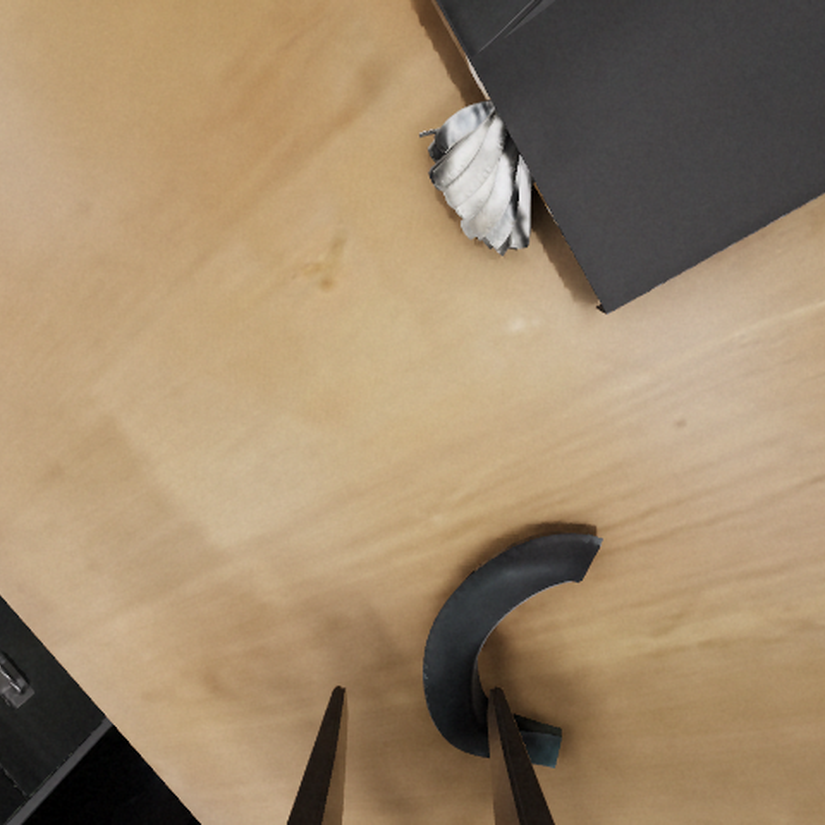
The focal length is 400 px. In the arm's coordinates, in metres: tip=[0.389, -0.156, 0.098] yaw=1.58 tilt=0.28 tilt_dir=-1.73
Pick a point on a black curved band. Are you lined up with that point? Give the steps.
Black curved band: at (495, 595)
Going straight down, the gripper lands at: (430, 653)
Error right in the image ≈ 0.016 m
Error up in the image ≈ 0.023 m
Image right, in the arm's axes = (cos(yaw), sin(yaw)) = (cos(1.58), sin(1.58)) = (-0.009, 1.000)
Image up, in the arm's axes = (-sin(yaw), cos(yaw)) = (-1.000, -0.009)
Move = error right × image right + error up × image up = 0.016 × (-0.009, 1.000) + 0.023 × (-1.000, -0.009) = (-0.023, 0.016) m
Goal = tip + move = (0.389, -0.156) + (-0.023, 0.016) = (0.366, -0.140) m
Distance to move = √((-0.023)² + 0.016²) = 0.028 m
Lined up (within 0.02 m)? 0.028 ≥ 0.02, so no
